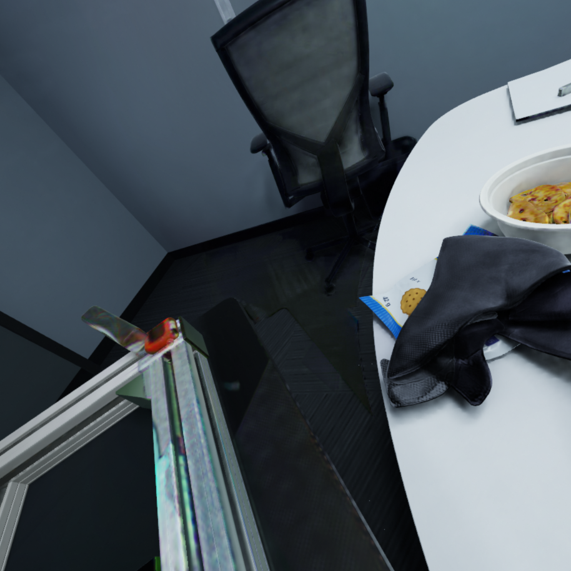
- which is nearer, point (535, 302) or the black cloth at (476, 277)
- The closer one is point (535, 302).
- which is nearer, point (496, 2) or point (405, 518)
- The closer one is point (405, 518).
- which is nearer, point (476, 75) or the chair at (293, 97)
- The closer one is the chair at (293, 97).
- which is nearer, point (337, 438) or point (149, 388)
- The closer one is point (149, 388).
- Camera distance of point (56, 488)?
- Roughly 23.8 centimeters from the viewpoint.
